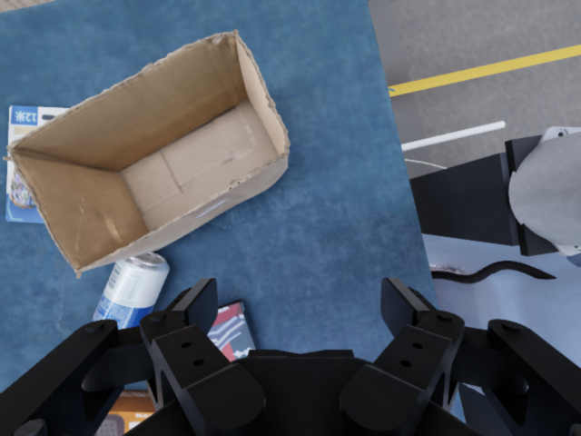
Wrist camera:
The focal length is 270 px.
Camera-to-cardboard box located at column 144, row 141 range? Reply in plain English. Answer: Along the camera's viewing axis, the cardboard box located at column 144, row 141 is 347 mm out.
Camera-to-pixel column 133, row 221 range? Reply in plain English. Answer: The photo places pixel column 133, row 221 at a depth of 370 mm.
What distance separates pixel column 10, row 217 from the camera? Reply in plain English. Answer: The range from the camera to pixel column 10, row 217 is 390 mm.
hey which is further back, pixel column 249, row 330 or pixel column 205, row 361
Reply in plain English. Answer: Out of pixel column 249, row 330 and pixel column 205, row 361, the one further from the camera is pixel column 249, row 330.
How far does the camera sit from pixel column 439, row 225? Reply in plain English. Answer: In this image, the depth of pixel column 439, row 225 is roughly 593 mm.
